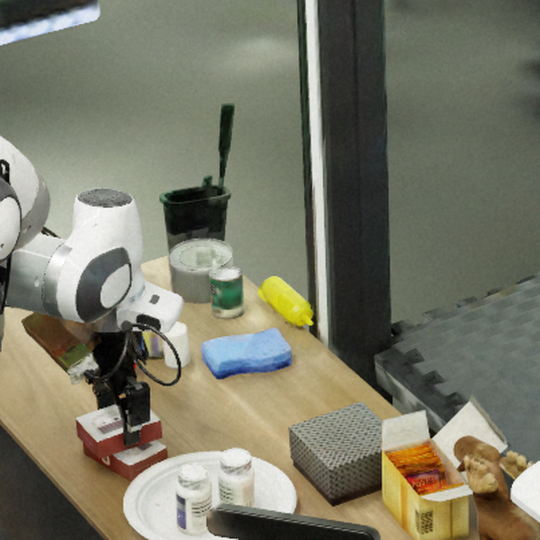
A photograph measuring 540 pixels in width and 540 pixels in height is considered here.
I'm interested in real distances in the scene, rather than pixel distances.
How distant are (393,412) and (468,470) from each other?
39.6cm

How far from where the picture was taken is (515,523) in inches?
129.46

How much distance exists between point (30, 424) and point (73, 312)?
39.6 centimetres

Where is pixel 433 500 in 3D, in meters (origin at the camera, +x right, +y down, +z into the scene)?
(0.199, 0.280, 3.384)

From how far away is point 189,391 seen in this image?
378.0 cm

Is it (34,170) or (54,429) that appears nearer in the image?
(34,170)

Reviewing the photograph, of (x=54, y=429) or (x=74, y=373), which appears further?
(x=54, y=429)

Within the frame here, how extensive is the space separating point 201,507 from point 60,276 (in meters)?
0.35

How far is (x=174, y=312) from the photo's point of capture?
3491 mm

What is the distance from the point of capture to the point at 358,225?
12.471ft

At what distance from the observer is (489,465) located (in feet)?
10.94

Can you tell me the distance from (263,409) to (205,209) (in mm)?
405

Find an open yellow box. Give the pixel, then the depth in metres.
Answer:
(432,527), 3.437 metres

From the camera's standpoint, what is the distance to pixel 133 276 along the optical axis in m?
3.47

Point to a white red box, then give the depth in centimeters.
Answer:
[99,422], 360.1 centimeters

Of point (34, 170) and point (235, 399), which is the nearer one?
point (34, 170)

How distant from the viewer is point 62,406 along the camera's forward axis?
3.76 m

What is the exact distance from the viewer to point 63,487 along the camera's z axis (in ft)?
11.81

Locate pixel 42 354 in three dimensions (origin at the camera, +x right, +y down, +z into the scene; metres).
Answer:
(-0.317, 0.117, 3.879)
